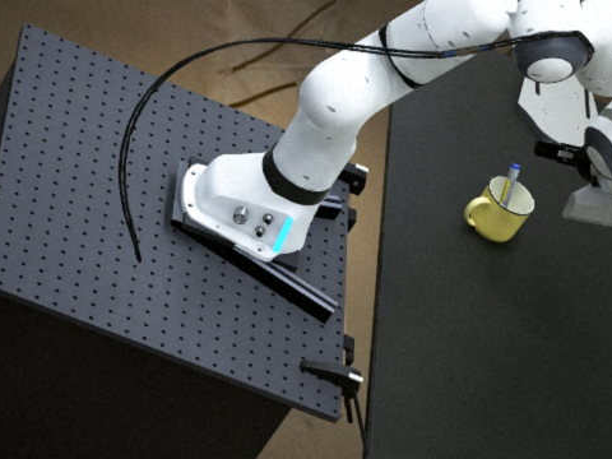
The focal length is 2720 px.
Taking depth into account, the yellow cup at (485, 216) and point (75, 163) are 0.8 m apart.
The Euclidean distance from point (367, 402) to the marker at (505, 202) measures 0.6 m.
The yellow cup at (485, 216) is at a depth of 4.8 m.
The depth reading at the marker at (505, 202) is 4.8 m.
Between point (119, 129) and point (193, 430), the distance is 0.5 m.
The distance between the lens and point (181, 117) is 4.6 m.
